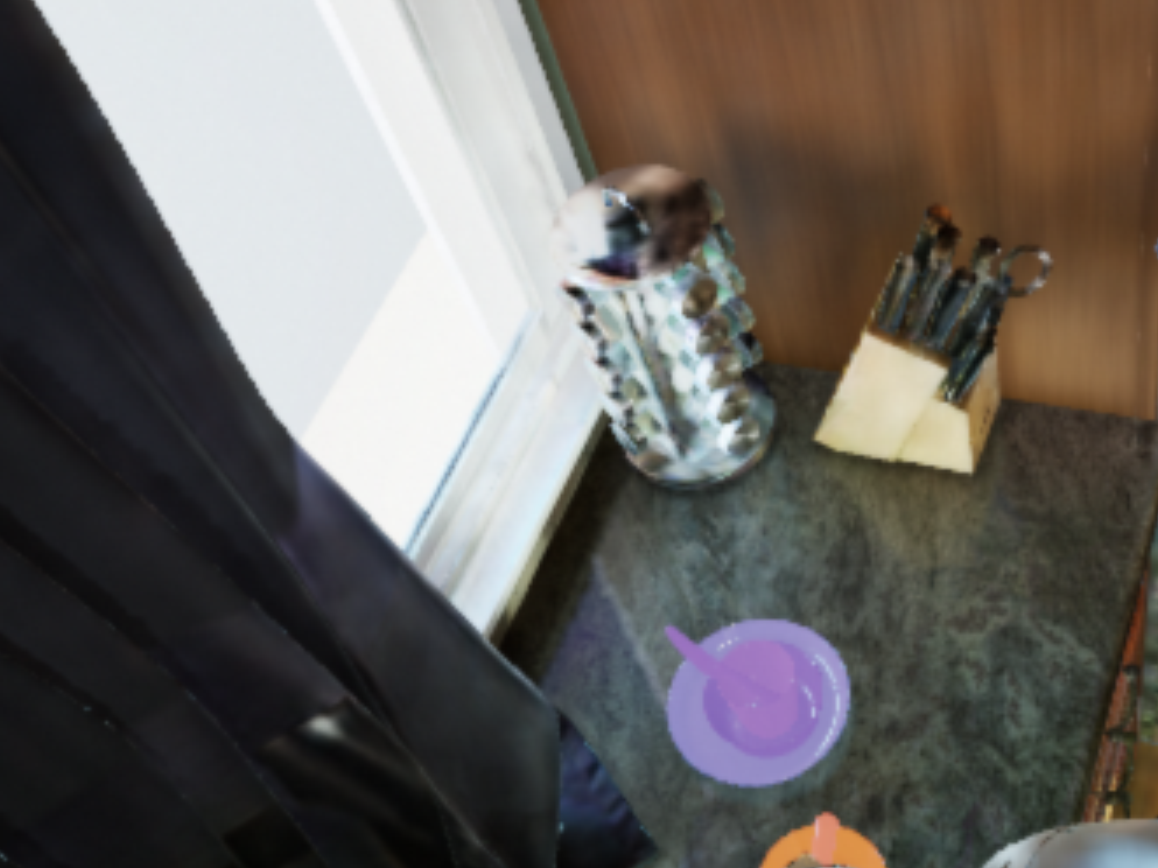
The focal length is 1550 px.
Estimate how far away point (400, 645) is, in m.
1.28
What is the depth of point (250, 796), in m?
1.16
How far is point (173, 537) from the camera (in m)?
1.01
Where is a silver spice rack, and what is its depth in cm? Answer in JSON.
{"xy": [613, 250], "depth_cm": 149.2}
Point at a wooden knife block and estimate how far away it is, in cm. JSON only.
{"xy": [886, 425], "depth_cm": 164.0}
